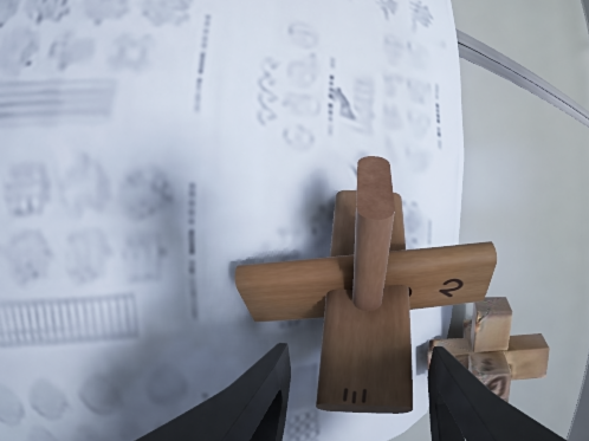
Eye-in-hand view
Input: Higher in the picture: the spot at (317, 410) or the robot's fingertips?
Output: The robot's fingertips are higher in the picture.
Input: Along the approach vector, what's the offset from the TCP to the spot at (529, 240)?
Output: Around 16.1cm forward.
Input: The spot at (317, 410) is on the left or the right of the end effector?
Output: Left, judging by the image.
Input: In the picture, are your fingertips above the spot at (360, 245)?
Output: No.
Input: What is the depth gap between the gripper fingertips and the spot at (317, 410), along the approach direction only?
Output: Around 2.8cm to go.
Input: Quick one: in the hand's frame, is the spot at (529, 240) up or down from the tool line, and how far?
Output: Move 3.0cm down.
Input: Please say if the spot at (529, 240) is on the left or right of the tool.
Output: Right, I think.
